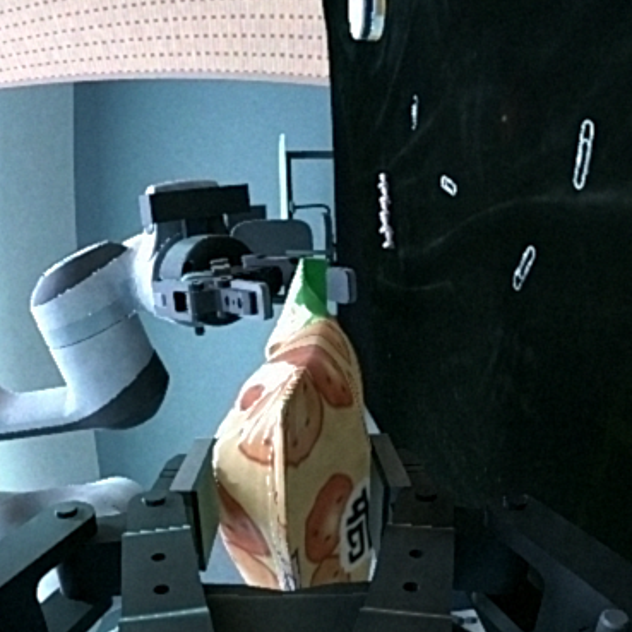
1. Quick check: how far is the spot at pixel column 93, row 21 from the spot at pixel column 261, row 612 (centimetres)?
About 148.2 cm
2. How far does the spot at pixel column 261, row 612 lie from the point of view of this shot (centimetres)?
About 7.3 cm
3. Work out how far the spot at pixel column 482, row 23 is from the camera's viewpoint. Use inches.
About 10.6 in
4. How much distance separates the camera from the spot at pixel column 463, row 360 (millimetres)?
About 338 mm
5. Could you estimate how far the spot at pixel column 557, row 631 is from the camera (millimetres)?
About 80 mm
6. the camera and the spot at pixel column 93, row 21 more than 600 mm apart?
Yes
